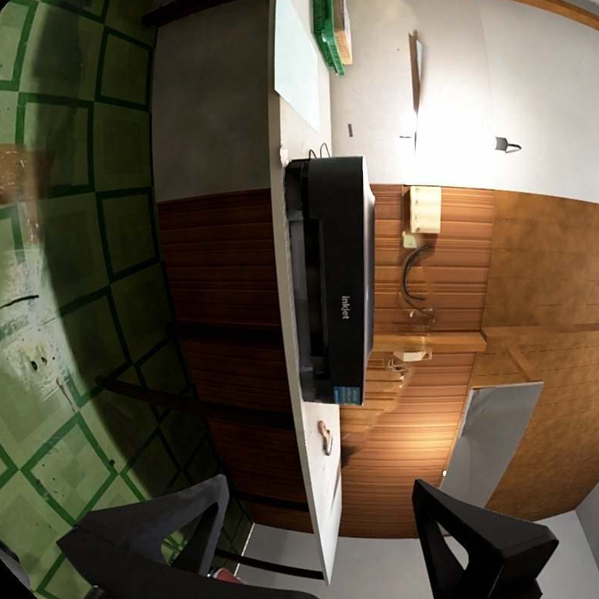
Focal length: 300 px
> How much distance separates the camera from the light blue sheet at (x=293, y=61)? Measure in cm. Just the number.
37.5
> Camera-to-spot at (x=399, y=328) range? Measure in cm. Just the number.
99.4
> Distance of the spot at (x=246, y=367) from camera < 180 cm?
Yes.
